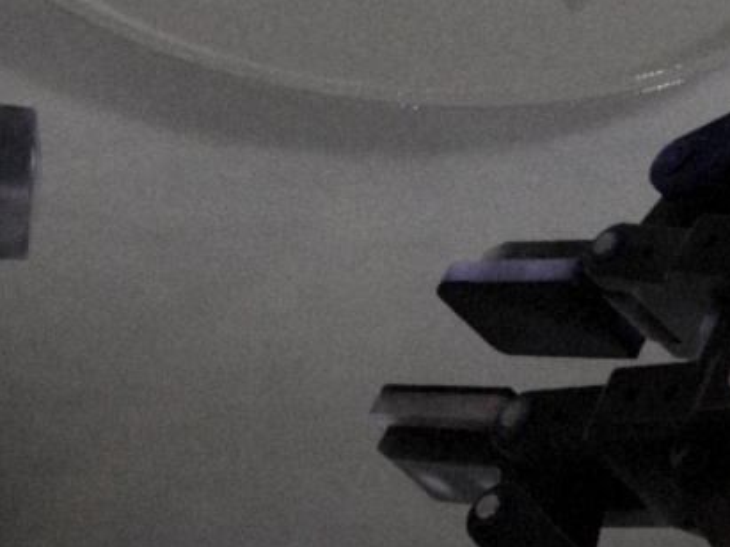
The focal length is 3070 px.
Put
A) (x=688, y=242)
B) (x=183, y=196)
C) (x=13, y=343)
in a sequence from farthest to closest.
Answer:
(x=183, y=196), (x=13, y=343), (x=688, y=242)

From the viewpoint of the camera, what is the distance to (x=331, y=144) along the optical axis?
0.777 metres

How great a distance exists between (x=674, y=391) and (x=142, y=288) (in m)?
0.254

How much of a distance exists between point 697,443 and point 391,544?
0.594 ft

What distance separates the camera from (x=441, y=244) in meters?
0.748

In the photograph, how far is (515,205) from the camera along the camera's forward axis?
0.764 metres

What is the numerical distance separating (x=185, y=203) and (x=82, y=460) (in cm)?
10.0

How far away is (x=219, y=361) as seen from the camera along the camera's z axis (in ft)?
2.304

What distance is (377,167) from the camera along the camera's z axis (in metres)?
0.771

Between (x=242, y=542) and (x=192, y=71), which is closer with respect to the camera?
(x=242, y=542)

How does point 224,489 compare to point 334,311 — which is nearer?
point 224,489

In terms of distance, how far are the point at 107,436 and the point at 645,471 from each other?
19.9cm

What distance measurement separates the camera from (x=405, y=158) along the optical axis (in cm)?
77.5

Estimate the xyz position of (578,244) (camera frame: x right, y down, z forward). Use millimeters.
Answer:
(38, -5, 549)

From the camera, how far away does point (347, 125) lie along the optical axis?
0.784 m

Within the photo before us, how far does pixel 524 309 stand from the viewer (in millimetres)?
553

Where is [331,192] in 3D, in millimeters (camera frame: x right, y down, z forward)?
(-8, -20, 760)

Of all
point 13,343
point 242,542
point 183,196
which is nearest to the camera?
point 242,542

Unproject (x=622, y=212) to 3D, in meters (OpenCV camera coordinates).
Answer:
(0.064, -0.015, 0.767)

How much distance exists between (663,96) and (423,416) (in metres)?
0.288

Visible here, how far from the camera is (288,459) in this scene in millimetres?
677

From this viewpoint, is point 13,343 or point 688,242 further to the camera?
point 13,343

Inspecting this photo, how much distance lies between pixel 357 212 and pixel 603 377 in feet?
0.265
